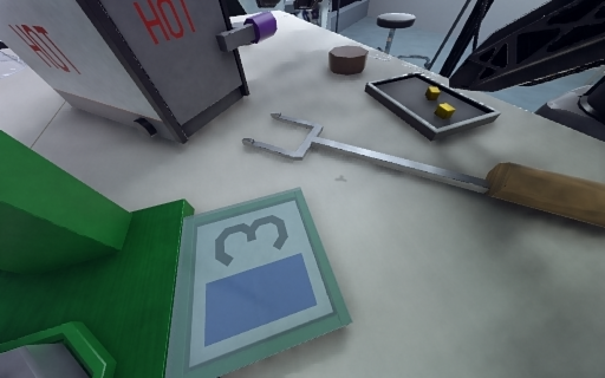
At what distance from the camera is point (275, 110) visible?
175mm

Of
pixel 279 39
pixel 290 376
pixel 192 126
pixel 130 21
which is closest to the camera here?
pixel 290 376

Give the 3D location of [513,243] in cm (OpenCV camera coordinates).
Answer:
(10.3, 2.7, 8.8)

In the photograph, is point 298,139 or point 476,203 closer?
point 476,203

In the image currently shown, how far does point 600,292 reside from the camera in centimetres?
7.5

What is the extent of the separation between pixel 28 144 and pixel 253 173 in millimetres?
207

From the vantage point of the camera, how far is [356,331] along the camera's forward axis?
2.76 inches

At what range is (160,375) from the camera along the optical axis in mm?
56

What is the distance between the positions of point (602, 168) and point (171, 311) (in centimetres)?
25.0

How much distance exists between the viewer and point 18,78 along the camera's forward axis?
257 millimetres

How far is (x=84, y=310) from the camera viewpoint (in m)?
0.067

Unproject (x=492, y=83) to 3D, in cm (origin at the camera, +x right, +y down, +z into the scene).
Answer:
(10.3, -5.8, 9.8)

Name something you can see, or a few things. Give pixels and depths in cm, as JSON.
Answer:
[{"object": "brown octagonal block", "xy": [350, 64], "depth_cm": 20.7}, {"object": "utensil", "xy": [541, 182], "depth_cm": 8.7}, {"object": "dish", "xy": [410, 102], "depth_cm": 16.4}]

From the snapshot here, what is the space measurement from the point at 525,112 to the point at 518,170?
119mm

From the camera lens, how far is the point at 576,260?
82 mm

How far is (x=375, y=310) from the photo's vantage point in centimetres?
7.4

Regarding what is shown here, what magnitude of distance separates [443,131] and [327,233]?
0.117 metres

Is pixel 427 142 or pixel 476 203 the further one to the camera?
pixel 427 142
